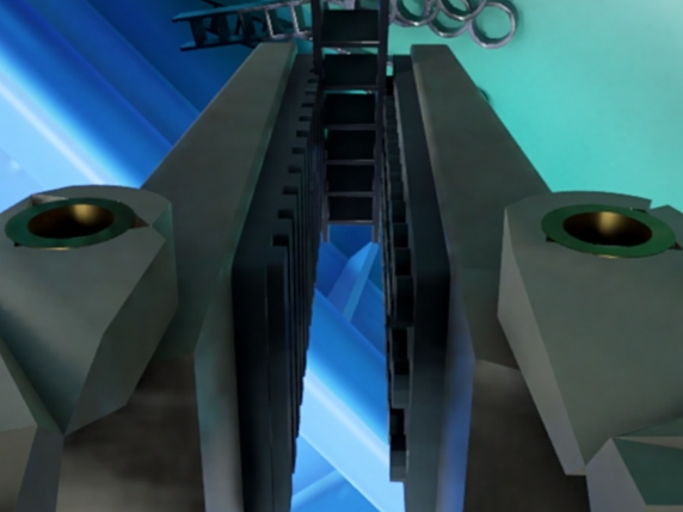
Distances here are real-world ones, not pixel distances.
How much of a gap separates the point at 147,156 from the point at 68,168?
0.043 ft

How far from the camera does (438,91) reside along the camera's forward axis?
0.271ft

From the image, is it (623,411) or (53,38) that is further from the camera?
(53,38)

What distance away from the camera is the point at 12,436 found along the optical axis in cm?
2.8

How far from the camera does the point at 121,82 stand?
19.8 centimetres

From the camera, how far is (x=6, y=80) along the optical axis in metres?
0.144

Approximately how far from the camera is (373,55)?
0.094m

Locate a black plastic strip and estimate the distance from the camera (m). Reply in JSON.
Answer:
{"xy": [344, 189], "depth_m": 0.107}

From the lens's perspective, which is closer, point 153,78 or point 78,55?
point 78,55

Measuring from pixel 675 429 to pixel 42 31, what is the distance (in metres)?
0.142

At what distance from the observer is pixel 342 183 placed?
10.8cm

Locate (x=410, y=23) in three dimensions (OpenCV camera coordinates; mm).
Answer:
(14, -47, 180)

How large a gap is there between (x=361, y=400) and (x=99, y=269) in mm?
123

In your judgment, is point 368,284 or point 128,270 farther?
point 368,284

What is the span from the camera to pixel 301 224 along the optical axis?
0.067 meters

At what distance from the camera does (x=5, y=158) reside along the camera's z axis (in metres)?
0.242

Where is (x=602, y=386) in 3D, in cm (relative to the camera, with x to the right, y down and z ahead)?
(0.9, 0.5, 3.3)

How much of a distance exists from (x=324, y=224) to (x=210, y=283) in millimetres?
67
